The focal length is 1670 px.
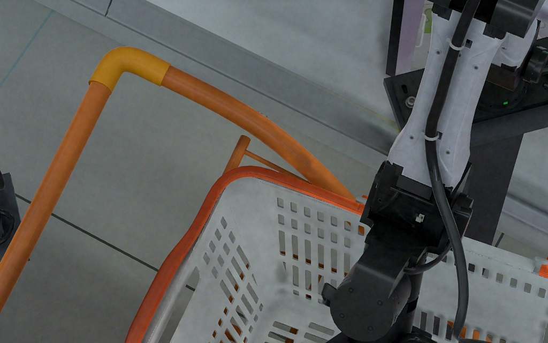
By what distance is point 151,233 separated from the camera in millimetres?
2511

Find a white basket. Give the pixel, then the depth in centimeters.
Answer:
[248,192], 168.5 centimeters

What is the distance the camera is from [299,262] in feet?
5.782

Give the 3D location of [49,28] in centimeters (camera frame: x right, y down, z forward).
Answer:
(-35.8, -22.8, 265.7)

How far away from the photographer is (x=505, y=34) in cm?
131.8

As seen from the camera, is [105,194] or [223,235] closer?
[223,235]

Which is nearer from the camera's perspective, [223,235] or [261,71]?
[223,235]

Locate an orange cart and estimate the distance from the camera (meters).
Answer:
(169,74), 1.642 meters

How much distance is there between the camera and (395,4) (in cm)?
228.5

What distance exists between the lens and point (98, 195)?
99.89 inches

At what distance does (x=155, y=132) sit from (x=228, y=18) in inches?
8.38

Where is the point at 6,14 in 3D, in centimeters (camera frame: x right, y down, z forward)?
(-42.9, -25.1, 266.9)

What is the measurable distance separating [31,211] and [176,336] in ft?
0.642

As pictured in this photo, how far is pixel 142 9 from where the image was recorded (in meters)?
2.539

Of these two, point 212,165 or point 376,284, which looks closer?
point 376,284

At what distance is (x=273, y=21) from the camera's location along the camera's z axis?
2522 mm

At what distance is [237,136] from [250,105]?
5.5 centimetres

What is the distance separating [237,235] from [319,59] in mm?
819

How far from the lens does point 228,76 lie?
2518 millimetres
